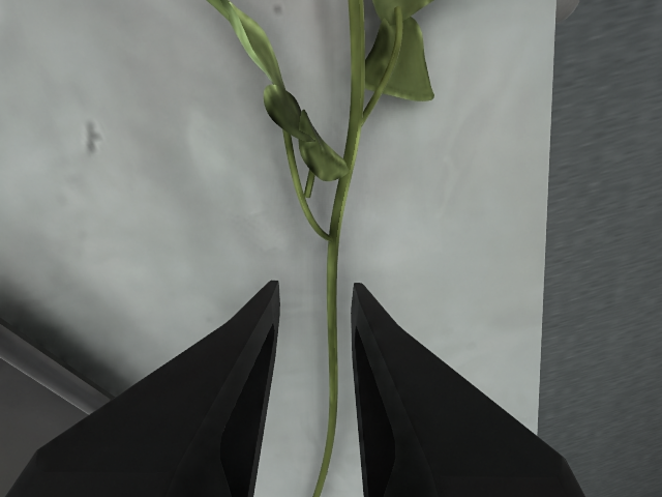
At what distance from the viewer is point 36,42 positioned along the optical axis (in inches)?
3.87

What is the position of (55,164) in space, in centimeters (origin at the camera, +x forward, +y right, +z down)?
(11.1, -9.3, -2.8)

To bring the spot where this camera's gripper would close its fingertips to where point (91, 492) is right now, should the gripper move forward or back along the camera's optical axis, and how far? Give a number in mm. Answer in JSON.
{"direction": "back", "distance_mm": 79}

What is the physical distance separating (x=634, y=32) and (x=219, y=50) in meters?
1.124

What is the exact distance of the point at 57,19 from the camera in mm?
97

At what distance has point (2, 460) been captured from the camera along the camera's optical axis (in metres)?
0.150

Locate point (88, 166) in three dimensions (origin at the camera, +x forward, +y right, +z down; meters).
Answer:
(0.112, -0.083, -0.028)

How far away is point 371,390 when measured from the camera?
96 millimetres

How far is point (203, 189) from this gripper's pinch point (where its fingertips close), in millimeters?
56

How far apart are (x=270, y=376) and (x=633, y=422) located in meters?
1.928

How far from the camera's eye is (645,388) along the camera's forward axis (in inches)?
51.15

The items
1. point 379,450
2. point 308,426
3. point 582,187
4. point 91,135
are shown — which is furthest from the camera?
point 582,187

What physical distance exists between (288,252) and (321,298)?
0.026 metres

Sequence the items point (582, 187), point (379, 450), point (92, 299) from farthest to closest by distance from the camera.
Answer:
1. point (582, 187)
2. point (92, 299)
3. point (379, 450)

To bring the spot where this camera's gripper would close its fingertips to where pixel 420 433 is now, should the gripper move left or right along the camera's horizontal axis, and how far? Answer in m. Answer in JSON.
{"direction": "right", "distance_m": 0.018}

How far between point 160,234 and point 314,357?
0.282 feet

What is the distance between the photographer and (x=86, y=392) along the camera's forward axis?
0.121 m

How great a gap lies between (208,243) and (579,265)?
122.6 centimetres

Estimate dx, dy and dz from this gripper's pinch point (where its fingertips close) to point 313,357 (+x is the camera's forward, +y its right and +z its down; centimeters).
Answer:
(3.9, -0.3, 3.5)

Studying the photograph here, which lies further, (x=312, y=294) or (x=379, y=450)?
(x=312, y=294)

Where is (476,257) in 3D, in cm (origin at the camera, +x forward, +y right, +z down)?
(14.6, 6.4, 0.4)

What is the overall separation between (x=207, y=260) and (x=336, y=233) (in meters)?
0.055

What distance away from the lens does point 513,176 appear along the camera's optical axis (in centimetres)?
13.4

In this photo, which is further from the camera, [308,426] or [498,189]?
[308,426]

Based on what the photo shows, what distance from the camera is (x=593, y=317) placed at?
112.1 cm

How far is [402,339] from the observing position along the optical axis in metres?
0.074

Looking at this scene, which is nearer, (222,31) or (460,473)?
(460,473)
